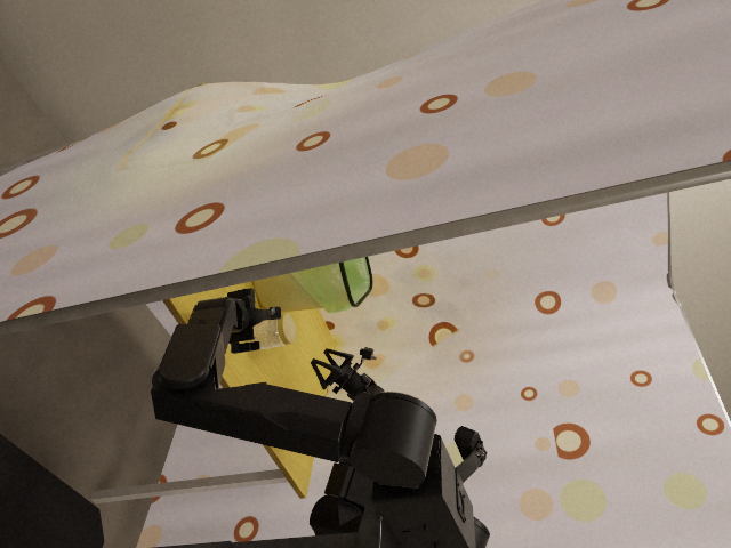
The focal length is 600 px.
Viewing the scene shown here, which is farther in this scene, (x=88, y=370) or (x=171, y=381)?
(x=88, y=370)

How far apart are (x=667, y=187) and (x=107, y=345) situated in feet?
6.532

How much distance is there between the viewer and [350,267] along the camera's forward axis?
5.808ft

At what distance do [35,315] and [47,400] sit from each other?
1.167 m

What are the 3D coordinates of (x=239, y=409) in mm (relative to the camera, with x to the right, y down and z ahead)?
(-199, 213, 950)

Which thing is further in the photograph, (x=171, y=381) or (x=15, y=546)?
(x=15, y=546)

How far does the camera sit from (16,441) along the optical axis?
172.2 cm

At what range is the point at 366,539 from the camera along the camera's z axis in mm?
986

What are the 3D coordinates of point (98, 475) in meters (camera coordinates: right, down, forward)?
(-0.882, 0.666, 1.992)

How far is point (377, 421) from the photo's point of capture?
923 millimetres

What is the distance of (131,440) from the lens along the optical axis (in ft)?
7.135

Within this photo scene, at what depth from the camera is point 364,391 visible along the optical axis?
1532 mm

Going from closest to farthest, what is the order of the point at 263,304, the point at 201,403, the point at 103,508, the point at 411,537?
the point at 201,403 < the point at 411,537 < the point at 263,304 < the point at 103,508

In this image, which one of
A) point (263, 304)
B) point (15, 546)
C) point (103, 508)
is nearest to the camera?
point (15, 546)

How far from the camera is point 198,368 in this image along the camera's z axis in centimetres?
100.0

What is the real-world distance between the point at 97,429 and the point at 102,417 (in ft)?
0.154

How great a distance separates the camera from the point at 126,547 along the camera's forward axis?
2.045 metres

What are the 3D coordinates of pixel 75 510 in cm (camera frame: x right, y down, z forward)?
(-74.9, 61.3, 155.8)

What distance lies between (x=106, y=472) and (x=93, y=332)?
0.474m

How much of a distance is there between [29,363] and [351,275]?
3.306 ft

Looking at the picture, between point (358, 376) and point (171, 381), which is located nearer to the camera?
point (171, 381)

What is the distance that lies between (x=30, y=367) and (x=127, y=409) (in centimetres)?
44.7

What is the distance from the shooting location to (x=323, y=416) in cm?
94.3
